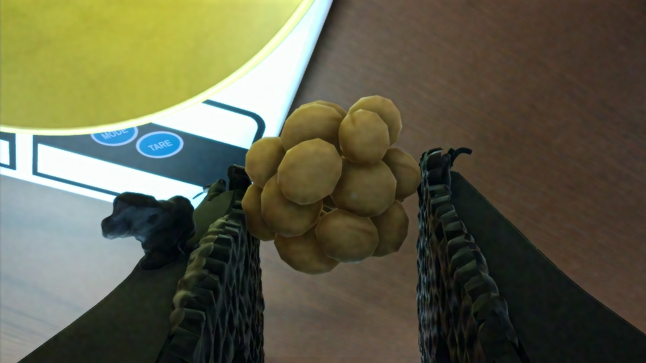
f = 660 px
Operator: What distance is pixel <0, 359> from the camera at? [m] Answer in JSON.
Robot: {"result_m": 0.325}
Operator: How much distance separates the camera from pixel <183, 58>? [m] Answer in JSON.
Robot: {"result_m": 0.127}
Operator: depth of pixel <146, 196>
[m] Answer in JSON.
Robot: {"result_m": 0.063}
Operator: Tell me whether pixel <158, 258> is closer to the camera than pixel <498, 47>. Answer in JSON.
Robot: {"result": true}
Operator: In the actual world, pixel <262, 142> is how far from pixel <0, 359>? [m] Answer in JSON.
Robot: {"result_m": 0.307}
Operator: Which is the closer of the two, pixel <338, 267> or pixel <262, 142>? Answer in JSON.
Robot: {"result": "pixel <262, 142>"}
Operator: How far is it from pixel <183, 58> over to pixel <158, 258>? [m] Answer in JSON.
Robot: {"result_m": 0.072}
